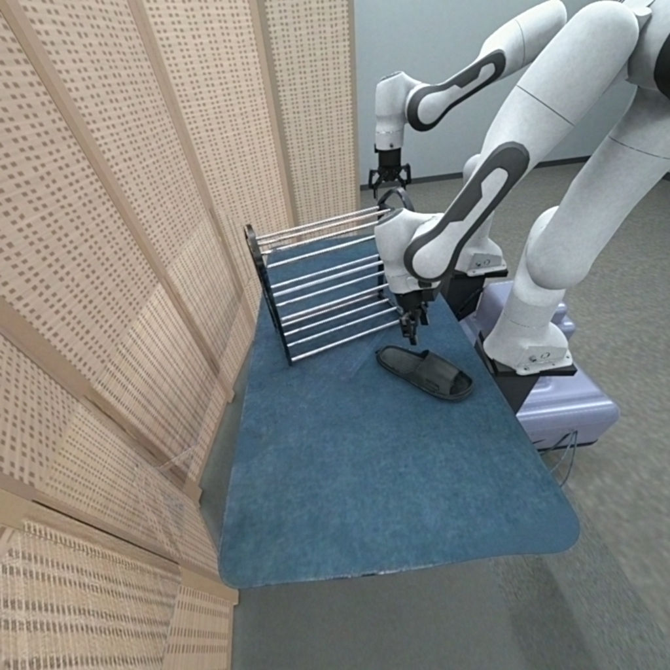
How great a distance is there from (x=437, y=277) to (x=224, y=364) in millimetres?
1397

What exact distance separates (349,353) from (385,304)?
0.282m

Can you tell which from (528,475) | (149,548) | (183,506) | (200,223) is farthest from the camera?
(200,223)

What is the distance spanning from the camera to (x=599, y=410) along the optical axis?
1.082 meters

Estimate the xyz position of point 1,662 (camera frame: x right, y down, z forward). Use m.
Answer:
(-0.424, 0.416, 0.370)

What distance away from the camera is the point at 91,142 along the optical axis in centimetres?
87.0

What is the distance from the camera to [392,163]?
947 mm

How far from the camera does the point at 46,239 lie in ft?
2.438

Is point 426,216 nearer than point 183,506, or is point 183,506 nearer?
point 426,216

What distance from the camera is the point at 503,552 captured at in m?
0.539

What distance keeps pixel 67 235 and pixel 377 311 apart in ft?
3.123

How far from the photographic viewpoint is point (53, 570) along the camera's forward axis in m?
0.457

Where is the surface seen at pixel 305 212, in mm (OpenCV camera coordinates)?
(-189, -793, 1892)

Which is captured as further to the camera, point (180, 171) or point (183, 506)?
point (180, 171)

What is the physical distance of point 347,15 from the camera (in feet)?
4.472

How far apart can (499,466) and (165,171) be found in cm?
152.0

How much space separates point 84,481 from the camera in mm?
604
